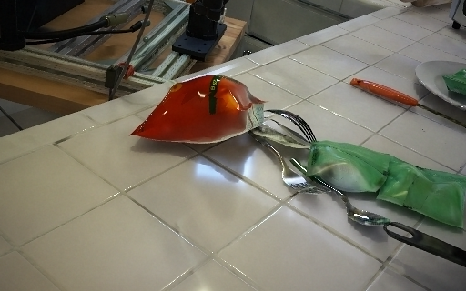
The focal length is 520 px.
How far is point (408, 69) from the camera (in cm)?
90.3
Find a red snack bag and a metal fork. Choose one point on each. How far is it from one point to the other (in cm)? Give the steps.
Red snack bag: at (203, 97), depth ≈ 52.9 cm
Metal fork: at (288, 175), depth ≈ 55.2 cm
Offset in the image plane ≈ 12.1 cm
Depth offset = 55.2 - 52.9 = 2.3 cm
Distance = √(offset in the image plane² + depth offset²) = √(12.1² + 2.3²) = 12.3 cm
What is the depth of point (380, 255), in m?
0.47
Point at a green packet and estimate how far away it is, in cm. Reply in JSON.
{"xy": [442, 194], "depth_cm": 54.4}
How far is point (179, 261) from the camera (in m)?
0.43
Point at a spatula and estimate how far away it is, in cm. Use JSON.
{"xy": [383, 89], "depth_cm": 77.1}
